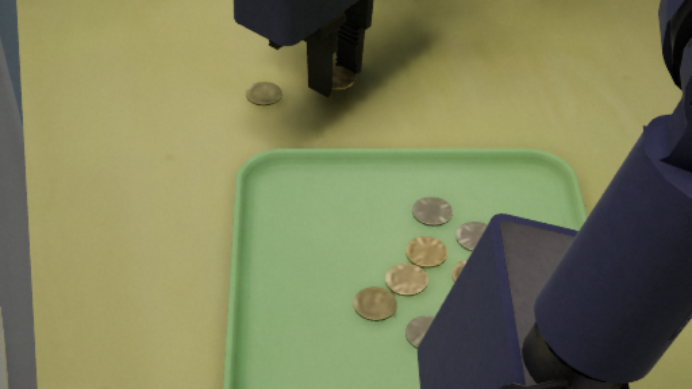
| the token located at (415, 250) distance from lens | 27.5 in. |
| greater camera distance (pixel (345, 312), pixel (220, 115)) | Pixel (220, 115). |
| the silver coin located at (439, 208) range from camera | 28.6 in. |
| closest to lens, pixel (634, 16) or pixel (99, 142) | Pixel (99, 142). |
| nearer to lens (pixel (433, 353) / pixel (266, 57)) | Pixel (433, 353). |
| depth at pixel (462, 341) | 19.2 in. |
